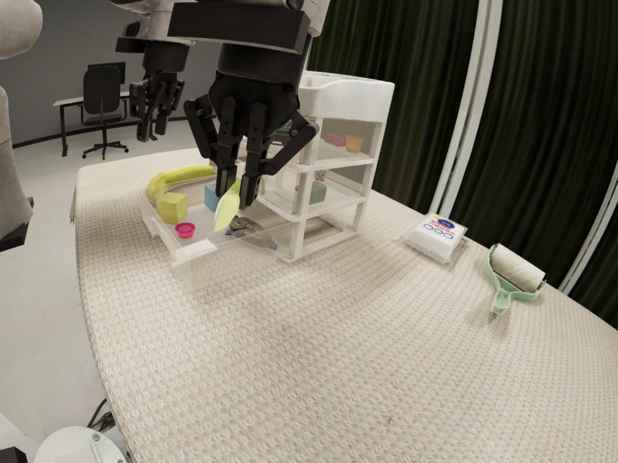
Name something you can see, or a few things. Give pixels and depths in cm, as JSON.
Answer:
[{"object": "lint roller", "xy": [526, 281], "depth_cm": 35.8}, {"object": "yellow cube", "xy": [176, 204], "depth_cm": 37.3}, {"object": "yellow-green packet", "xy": [230, 207], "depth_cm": 25.2}, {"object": "white sponge pack", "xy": [421, 236], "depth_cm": 43.2}]

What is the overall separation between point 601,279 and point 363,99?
779mm

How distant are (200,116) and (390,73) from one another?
0.708 m

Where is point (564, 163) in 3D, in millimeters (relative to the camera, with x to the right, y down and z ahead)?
(671, -178, 522)

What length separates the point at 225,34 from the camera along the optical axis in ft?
0.459

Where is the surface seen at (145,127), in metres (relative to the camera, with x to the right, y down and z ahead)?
(-0.269, -0.172, 0.395)

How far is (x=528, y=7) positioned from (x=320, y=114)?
787mm

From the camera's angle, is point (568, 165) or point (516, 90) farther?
point (516, 90)

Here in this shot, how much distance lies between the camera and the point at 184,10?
13.3 cm

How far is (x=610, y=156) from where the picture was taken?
1.347 ft

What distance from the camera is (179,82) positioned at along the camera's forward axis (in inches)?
17.18

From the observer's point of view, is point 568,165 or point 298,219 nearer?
point 298,219

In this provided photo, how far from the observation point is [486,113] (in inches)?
25.72

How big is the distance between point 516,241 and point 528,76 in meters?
0.472

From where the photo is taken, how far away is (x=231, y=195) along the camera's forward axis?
0.247m

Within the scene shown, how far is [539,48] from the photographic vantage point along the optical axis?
471 millimetres

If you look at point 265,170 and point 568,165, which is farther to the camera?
point 568,165

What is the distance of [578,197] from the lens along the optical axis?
508 millimetres
